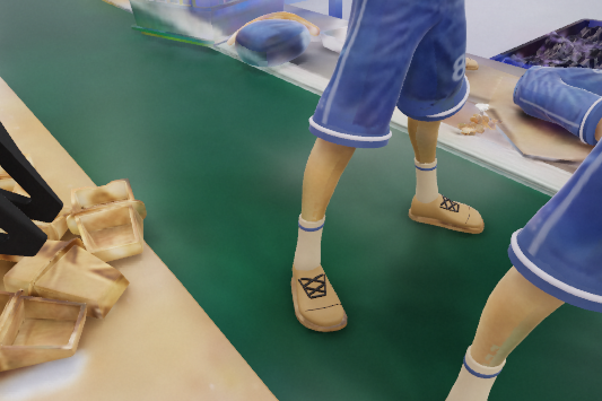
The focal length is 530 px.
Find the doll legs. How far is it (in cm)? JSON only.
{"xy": [428, 41], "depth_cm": 38.7}
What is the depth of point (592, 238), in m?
0.230
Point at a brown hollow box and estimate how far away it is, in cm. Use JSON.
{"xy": [45, 323], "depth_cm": 42.3}
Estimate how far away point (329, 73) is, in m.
0.927
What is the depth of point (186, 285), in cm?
48.1
